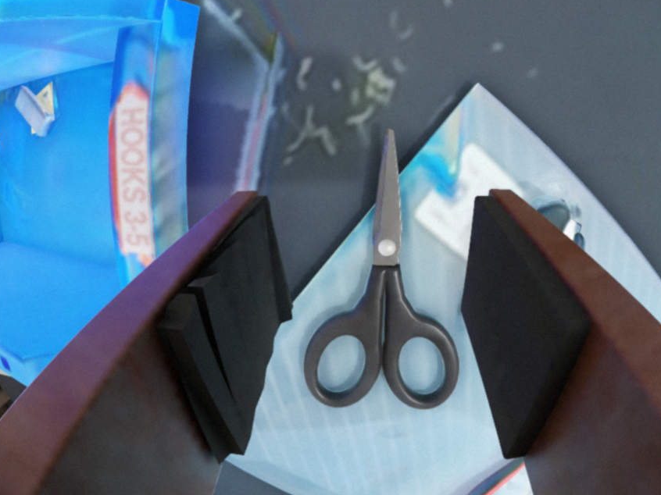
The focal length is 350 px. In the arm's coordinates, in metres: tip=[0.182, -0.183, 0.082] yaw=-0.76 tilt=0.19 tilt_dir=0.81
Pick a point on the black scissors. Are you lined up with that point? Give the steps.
Black scissors: at (406, 316)
Where the gripper would land: (375, 197)
Error right in the image ≈ 0.012 m
Error up in the image ≈ -0.044 m
Image right, in the arm's axes = (cos(yaw), sin(yaw)) = (cos(-0.76), sin(-0.76)) = (0.725, -0.689)
Image up, in the arm's axes = (-sin(yaw), cos(yaw)) = (0.689, 0.725)
Move = error right × image right + error up × image up = 0.012 × (0.725, -0.689) + (-0.044) × (0.689, 0.725) = (-0.022, -0.040) m
New position = tip + move = (0.182, -0.183) + (-0.022, -0.040) = (0.160, -0.223) m
Length of the move = √((-0.022)² + (-0.040)²) = 0.046 m
Lined up (within 0.02 m)? 0.046 ≥ 0.02, so no
